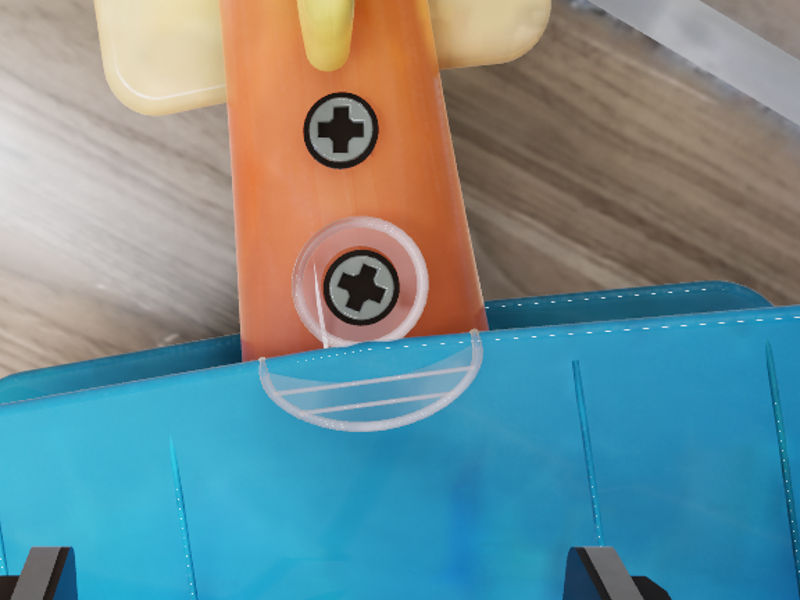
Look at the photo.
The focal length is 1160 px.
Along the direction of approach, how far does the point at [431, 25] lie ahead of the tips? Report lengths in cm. Approximately 11.3 centimetres.
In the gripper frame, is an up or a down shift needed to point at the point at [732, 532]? The gripper should go down.
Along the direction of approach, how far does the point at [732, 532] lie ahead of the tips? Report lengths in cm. Approximately 5.2 centimetres.
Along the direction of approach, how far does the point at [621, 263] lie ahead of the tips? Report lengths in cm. Approximately 19.8 centimetres.
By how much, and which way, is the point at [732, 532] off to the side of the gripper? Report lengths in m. 0.097 metres right, approximately.
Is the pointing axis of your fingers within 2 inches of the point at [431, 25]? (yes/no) no
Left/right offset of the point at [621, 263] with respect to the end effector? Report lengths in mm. 110 millimetres right.
